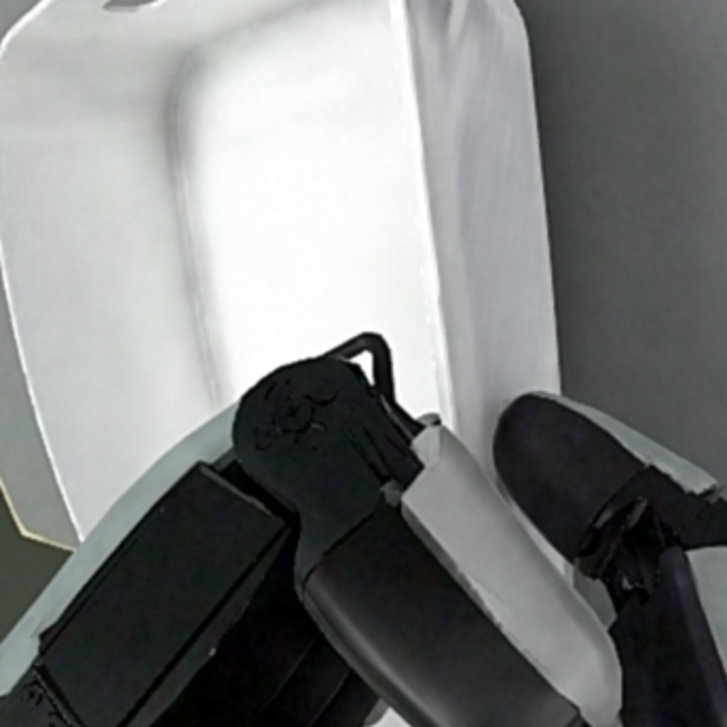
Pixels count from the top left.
pixel (351, 618) depth (from camera):
5.2 cm
distance pixel (144, 172) to pixel (127, 364):
8.8 cm
lens-to-pixel (594, 552) distance:
12.0 cm
d(pixel (301, 626), pixel (351, 618)):
1.3 cm
pixel (144, 172) depth estimate:
27.2 cm
pixel (301, 626) depth from viewpoint:
6.2 cm
deeper of pixel (127, 364) and pixel (504, 389):
pixel (127, 364)
true distance pixel (594, 552) to pixel (269, 379):
8.4 cm
